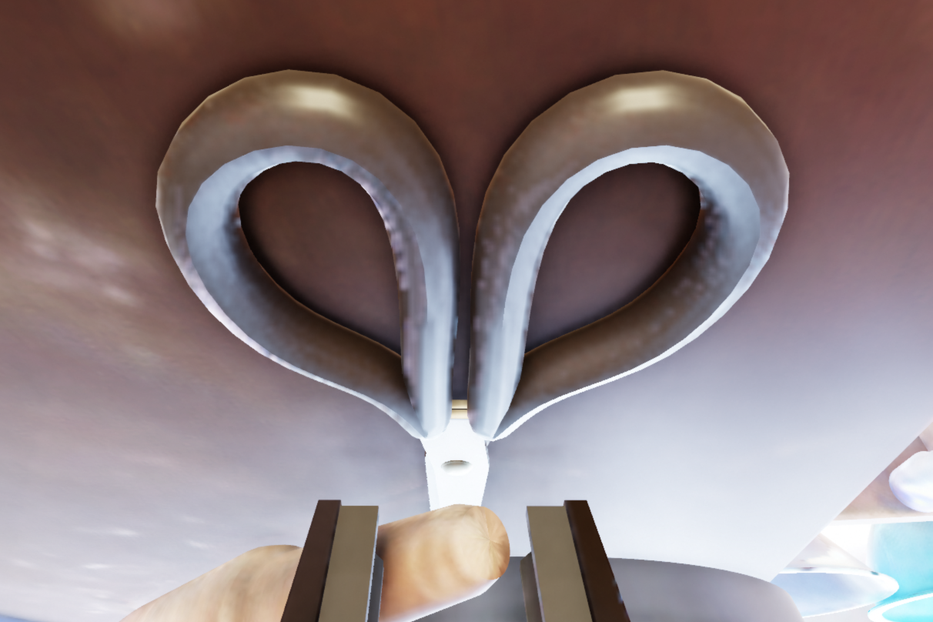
Give the along-axis distance from the fingertip plane to pixel (272, 583). Use centimetres.
1.9
What's the lateral misalignment of pixel (191, 609) relative to the jaws? Use centimetres. Use signs: + is right.
-8.1
Calculate the tool-frame translation, excluding approach, that aligns the gripper with pixel (259, 563). Use centimetres. Count right and up as positive.
(-5.8, -5.6)
To aim at pixel (272, 583), must I shift up or down in what my camera sees?
down
How far does the TCP still need to travel forward to reach the level of pixel (191, 609)? Use centimetres.
2.8
Going 1.3 centimetres along the direction the fingers point: short of pixel (259, 563) still?
Yes.
